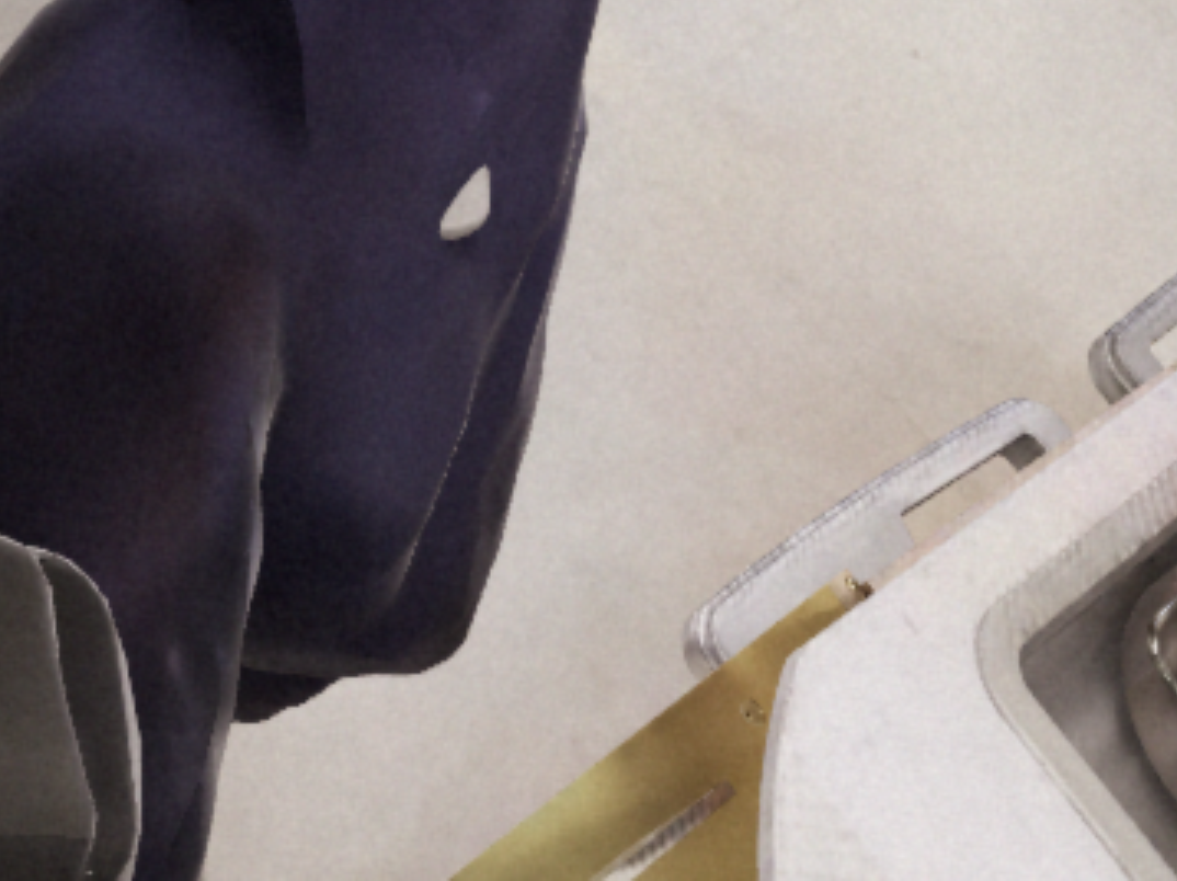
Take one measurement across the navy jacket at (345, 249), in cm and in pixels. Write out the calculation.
True size ≈ 21.6 cm
Endpoints: (10, 47), (541, 368)
Size in pixels = √((541 - 10)² + (368 - 47)²) = 620 px
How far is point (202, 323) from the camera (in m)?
0.61
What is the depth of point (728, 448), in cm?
146.8
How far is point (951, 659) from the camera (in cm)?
69.5
